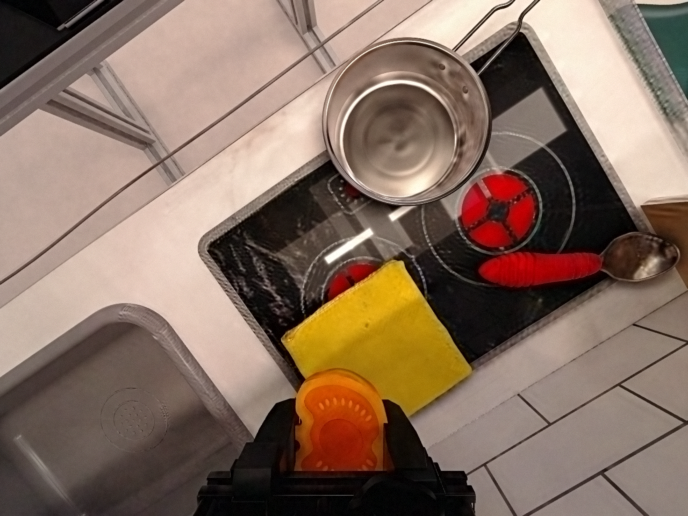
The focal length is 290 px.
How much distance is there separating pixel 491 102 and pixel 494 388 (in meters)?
0.206

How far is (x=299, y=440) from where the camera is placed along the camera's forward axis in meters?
0.136

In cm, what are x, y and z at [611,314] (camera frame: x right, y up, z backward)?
(19.7, -4.2, -21.6)

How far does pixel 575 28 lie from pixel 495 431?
0.925 ft

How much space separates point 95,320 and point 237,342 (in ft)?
0.334

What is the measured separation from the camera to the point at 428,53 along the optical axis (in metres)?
0.173

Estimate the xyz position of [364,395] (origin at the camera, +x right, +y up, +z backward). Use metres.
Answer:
(0.009, -0.061, -0.129)

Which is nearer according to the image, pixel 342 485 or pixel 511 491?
pixel 342 485

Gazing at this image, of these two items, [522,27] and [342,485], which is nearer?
[342,485]

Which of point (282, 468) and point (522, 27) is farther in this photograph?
point (522, 27)

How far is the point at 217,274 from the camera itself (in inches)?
8.31

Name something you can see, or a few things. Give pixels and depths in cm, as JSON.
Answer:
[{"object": "red handled spoon", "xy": [624, 260], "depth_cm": 20.6}, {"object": "silver metal pot", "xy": [394, 140], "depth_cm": 19.8}]

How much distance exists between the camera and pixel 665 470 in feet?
0.446

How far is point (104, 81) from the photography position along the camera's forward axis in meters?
0.685

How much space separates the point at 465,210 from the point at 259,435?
0.597 ft

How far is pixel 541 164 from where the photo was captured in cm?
20.3

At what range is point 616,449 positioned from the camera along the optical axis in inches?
6.07

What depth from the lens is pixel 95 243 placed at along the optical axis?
0.702 feet
